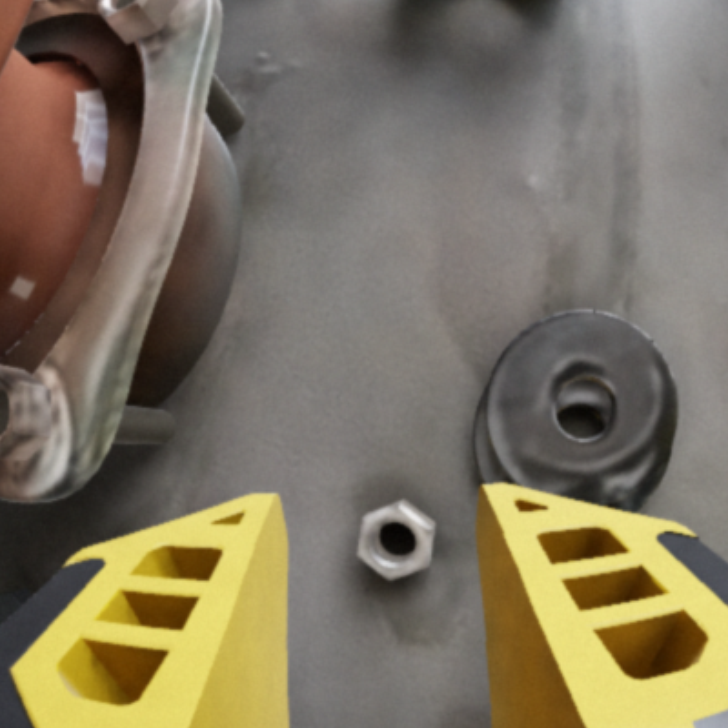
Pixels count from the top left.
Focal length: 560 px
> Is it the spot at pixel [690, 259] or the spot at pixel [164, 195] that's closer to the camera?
I'd say the spot at pixel [164, 195].
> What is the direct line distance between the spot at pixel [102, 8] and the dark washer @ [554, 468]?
Roughly 136 mm in a straight line.
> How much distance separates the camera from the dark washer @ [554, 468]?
About 112 mm from the camera.
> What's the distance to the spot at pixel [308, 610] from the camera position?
It's 124 mm away.
